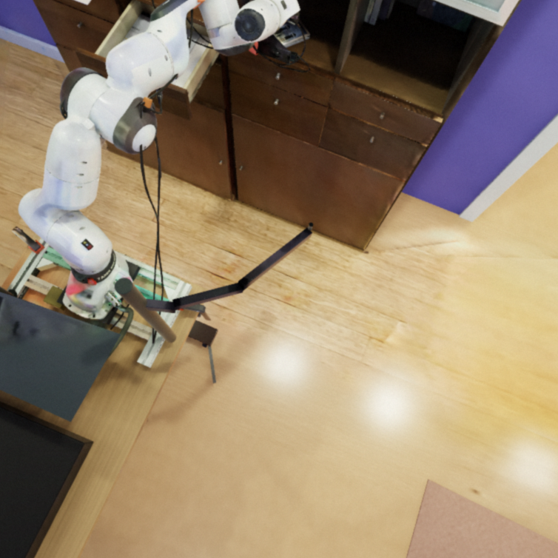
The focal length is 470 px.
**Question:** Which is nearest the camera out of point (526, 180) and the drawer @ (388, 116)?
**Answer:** the drawer @ (388, 116)

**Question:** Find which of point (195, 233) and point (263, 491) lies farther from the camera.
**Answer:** point (195, 233)

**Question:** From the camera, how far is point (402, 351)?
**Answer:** 2.26 meters

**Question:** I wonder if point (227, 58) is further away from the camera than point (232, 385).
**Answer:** nope

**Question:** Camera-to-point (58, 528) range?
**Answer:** 1.35 meters

